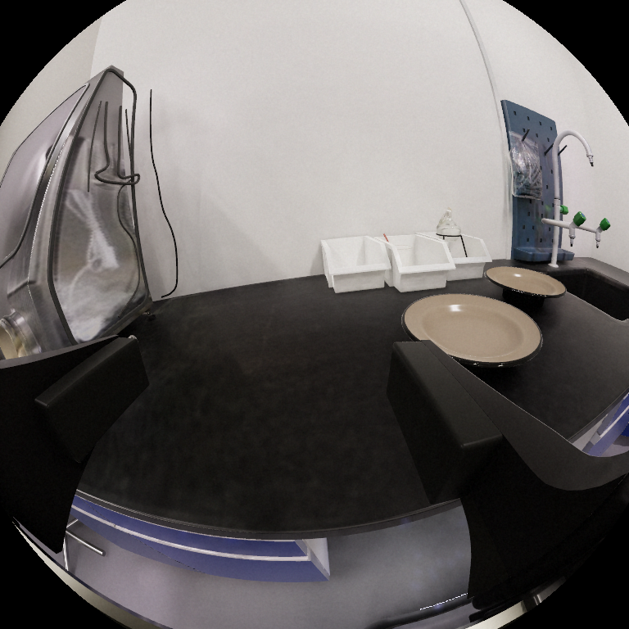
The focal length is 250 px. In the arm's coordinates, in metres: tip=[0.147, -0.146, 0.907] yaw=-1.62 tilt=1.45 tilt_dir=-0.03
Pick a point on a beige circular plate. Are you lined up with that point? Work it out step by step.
Beige circular plate: at (492, 322)
Going straight down, the gripper lands at: (343, 588)
Gap right in the image ~ 0.309 m
Gap up in the image ~ 0.257 m
Image right, in the arm's axes = (cos(yaw), sin(yaw)) = (cos(-1.62), sin(-1.62)) = (-0.049, -0.999)
Image up, in the arm's axes = (-sin(yaw), cos(yaw)) = (0.999, -0.049)
Move = gap right * image right + gap up * image up = 0.309 * (-0.049, -0.999) + 0.257 * (0.999, -0.049) = (0.242, -0.321) m
New position = tip + move = (0.147, -0.146) + (0.242, -0.321) = (0.389, -0.467) m
Length of the move = sqrt(0.242**2 + (-0.321)**2) = 0.402 m
Lined up (within 0.02 m)? 0.402 >= 0.02, so no
